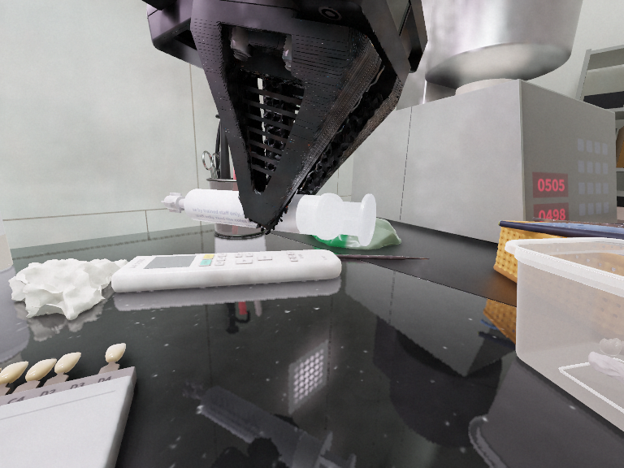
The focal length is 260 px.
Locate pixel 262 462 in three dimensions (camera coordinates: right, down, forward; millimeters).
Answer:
(-16, 71, 82)

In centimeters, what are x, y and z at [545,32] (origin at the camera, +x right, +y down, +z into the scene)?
(31.9, -27.5, 36.1)

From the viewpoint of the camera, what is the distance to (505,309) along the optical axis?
18.2cm

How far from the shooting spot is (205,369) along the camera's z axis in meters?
0.12

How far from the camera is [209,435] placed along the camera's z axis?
9.0 cm

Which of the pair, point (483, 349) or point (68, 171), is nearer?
point (483, 349)

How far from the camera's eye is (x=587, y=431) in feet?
0.31

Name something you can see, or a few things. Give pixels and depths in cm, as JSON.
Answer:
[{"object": "pointed probe", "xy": [344, 256], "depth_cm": 27.9}, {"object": "white remote control", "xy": [203, 270], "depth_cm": 20.0}, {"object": "crumpled white tissue", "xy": [72, 291], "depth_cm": 16.3}, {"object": "white syringe", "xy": [322, 224], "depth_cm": 10.8}]

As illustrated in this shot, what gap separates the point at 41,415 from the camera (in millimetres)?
86

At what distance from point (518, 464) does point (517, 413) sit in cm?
2.3

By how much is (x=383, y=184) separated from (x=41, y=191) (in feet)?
1.67

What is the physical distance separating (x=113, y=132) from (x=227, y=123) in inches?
14.53

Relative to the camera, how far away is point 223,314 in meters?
0.17

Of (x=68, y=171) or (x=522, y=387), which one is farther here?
(x=68, y=171)

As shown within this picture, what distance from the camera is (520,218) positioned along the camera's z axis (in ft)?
1.02

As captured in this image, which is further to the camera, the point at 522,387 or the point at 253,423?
the point at 522,387

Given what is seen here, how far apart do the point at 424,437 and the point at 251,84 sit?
0.15 metres

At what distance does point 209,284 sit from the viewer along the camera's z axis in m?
0.20
